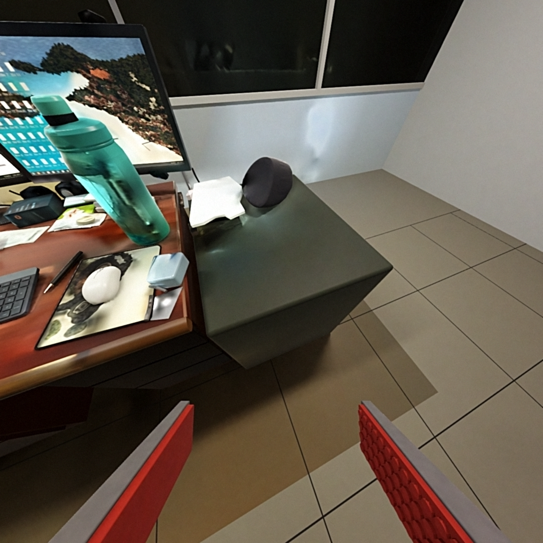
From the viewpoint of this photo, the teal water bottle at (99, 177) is 0.34 m away.
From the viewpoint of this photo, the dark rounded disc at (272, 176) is 0.65 m away.
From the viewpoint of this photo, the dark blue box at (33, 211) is 0.53 m away.
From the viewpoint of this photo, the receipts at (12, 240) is 0.50 m away.
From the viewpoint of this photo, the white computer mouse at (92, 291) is 0.35 m away.
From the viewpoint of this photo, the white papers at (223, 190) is 0.67 m away.
